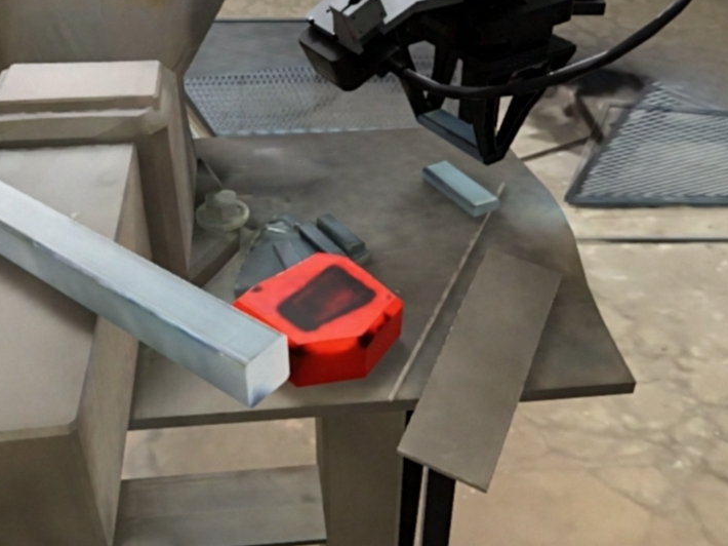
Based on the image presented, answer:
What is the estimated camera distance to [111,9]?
0.436 m

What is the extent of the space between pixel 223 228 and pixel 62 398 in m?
0.239

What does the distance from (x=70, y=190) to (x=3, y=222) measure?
60mm

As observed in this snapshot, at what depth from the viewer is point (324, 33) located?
45.6cm

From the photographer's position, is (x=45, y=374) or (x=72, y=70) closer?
(x=45, y=374)

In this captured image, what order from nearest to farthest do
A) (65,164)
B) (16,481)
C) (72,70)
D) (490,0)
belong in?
(16,481)
(65,164)
(72,70)
(490,0)

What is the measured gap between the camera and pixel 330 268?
0.444 meters

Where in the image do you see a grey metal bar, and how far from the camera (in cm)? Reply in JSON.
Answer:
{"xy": [230, 342], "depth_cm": 25.9}

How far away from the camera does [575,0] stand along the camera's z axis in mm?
804

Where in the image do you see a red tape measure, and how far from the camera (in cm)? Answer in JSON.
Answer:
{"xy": [346, 301], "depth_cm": 42.5}

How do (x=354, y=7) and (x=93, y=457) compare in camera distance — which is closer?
(x=93, y=457)

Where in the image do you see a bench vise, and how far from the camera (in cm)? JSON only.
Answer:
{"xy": [85, 34], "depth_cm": 43.5}

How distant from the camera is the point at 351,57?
1.462ft

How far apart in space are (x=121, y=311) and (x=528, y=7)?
28.3cm

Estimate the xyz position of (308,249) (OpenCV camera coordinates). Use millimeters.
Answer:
(-33, -14, 500)

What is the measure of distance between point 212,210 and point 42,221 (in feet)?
0.621

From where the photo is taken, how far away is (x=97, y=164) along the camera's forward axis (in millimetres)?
387

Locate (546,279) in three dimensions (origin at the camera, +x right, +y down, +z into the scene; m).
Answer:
(0.102, 0.004, 0.483)

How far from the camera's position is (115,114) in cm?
40.2

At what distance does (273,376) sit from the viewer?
10.47 inches

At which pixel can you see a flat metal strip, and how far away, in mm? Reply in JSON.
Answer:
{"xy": [483, 361], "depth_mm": 429}
